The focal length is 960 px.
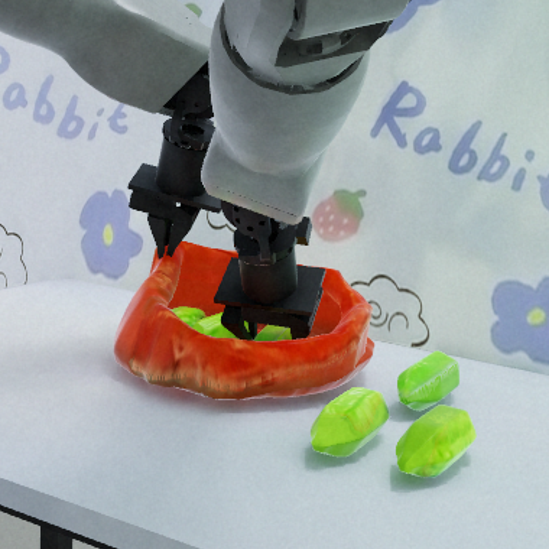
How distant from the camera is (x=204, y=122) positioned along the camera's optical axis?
1031mm

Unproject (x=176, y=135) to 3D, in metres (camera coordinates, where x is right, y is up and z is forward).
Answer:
(-0.099, 0.142, 0.971)

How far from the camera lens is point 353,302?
1043 millimetres

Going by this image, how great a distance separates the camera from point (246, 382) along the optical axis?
90.4 cm

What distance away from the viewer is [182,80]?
92.5 centimetres

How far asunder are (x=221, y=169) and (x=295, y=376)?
0.250 metres

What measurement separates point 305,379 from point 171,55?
1.085 feet

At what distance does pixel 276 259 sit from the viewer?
3.034ft

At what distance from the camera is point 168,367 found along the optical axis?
3.022 feet

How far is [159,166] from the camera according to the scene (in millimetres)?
1016

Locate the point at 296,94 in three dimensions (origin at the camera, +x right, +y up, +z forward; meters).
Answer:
(0.013, 0.110, 0.588)

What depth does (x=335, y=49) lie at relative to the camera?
0.558m

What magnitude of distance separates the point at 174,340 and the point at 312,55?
43.0cm

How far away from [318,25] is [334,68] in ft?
0.328

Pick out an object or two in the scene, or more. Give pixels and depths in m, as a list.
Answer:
- green elongated vegetable (429, 374): 0.945 m
